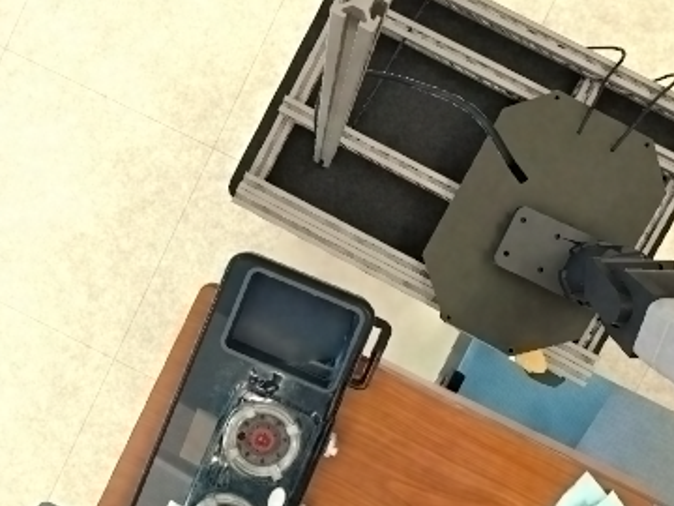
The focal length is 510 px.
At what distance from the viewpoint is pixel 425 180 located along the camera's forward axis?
0.61 m

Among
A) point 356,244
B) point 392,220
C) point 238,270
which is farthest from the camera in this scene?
point 392,220

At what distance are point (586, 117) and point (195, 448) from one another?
0.56m

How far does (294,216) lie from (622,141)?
36.6cm

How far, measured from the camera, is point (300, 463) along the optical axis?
22.66 inches

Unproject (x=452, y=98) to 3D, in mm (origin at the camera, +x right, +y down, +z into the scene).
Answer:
(55, -78, 265)

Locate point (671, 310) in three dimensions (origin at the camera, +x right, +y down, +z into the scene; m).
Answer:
(0.250, 0.042, 0.428)

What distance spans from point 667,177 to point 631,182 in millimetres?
72

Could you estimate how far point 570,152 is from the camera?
1.961 feet

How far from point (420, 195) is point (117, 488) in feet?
1.69

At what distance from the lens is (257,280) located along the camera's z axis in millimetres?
598

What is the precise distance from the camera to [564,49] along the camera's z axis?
0.61 meters

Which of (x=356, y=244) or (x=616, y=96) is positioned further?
(x=616, y=96)

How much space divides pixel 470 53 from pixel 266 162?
26.4cm

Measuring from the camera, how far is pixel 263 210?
60.3 cm

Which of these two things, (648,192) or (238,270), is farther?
(648,192)

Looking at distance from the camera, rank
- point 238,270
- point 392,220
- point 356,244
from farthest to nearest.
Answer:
point 392,220 > point 356,244 > point 238,270

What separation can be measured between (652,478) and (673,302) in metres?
0.41

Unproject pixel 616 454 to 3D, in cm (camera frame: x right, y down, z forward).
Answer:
(38.6, 28.2, 78.5)

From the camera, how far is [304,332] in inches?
23.71

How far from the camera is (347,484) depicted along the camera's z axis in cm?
62.2

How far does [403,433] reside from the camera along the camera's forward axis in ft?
2.05
